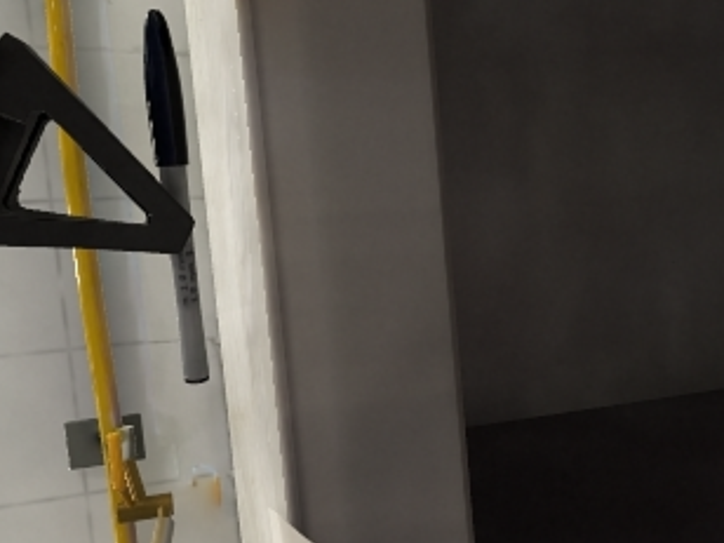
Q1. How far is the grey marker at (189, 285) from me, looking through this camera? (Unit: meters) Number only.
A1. 0.241

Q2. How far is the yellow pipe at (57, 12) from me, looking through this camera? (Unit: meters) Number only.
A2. 0.642

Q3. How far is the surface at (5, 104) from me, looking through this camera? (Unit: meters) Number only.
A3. 0.194

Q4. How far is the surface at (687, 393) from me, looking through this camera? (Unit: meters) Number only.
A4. 0.834

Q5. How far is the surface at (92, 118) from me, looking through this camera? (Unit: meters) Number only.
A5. 0.209

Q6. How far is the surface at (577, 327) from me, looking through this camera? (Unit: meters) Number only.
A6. 0.798

